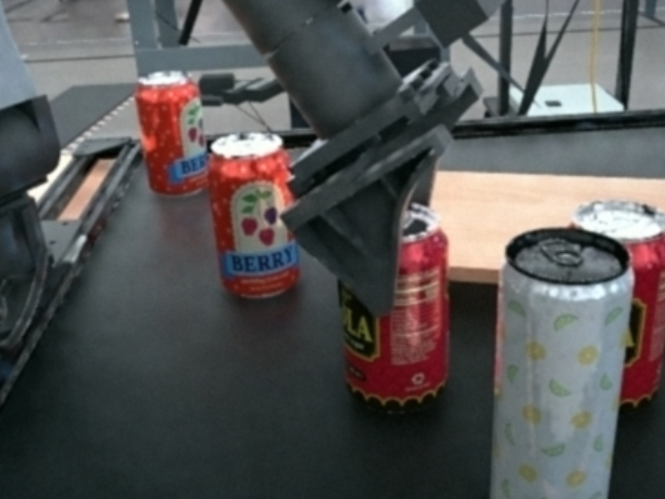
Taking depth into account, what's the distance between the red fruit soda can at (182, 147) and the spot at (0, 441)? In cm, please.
40.1 centimeters

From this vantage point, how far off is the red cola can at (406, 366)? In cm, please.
Its depth is about 48.3 centimeters.

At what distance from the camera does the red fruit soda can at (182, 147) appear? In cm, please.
83.4 centimeters from the camera.

